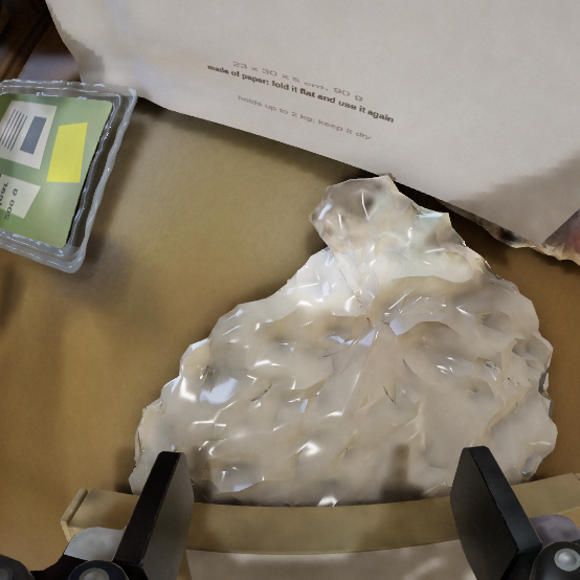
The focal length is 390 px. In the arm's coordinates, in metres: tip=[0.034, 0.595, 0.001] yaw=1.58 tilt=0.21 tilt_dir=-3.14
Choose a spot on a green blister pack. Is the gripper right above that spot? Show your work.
Green blister pack: at (34, 152)
Where the gripper would land: (318, 413)
Gap right in the picture ≈ -0.134 m
Gap up in the picture ≈ 0.110 m
Picture right, in the arm's axes = (cos(yaw), sin(yaw)) = (cos(1.58), sin(1.58)) = (-0.009, 1.000)
Picture up, in the arm's axes = (-sin(yaw), cos(yaw)) = (-1.000, -0.009)
Move = gap right × picture right + gap up × picture up = -0.134 × (-0.009, 1.000) + 0.110 × (-1.000, -0.009) = (-0.109, -0.135) m
Goal = tip + move = (0.034, 0.595) + (-0.109, -0.135) = (-0.075, 0.460) m
Distance to move = √((-0.109)² + (-0.135)²) = 0.174 m
Lined up (within 0.02 m)? 0.174 ≥ 0.02, so no
